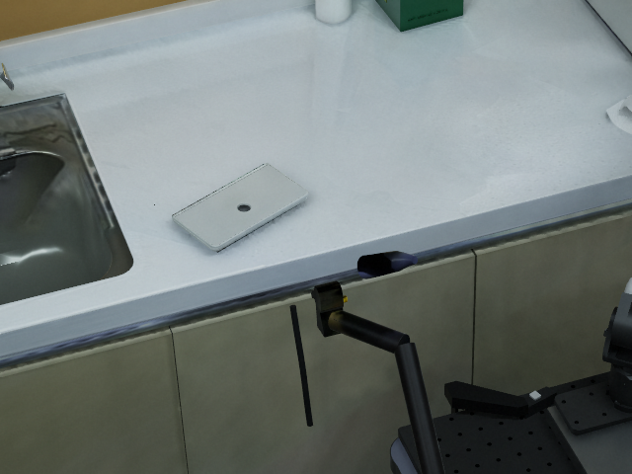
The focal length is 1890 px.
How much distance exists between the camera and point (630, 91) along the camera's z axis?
2.938 meters

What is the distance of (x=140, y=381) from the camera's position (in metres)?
2.730

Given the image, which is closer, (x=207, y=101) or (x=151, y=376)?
(x=151, y=376)

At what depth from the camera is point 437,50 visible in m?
3.040

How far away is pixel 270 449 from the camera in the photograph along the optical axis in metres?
2.910

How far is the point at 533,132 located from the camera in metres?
2.867

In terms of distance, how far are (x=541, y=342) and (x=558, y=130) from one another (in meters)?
0.341

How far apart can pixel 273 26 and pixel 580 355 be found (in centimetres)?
73.5

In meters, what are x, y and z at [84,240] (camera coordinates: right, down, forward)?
(-0.360, 0.005, 2.936)

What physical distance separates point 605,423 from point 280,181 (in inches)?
24.31

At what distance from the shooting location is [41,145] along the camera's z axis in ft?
9.553

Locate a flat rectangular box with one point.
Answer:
(220, 214)

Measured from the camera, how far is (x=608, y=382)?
2.503 metres

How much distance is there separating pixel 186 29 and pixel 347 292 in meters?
0.607

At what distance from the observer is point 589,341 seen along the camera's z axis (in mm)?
3000

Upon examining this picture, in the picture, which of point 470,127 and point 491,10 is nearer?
point 470,127

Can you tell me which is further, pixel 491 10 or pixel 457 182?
pixel 491 10

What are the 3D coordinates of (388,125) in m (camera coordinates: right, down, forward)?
(0.111, -0.170, 2.893)
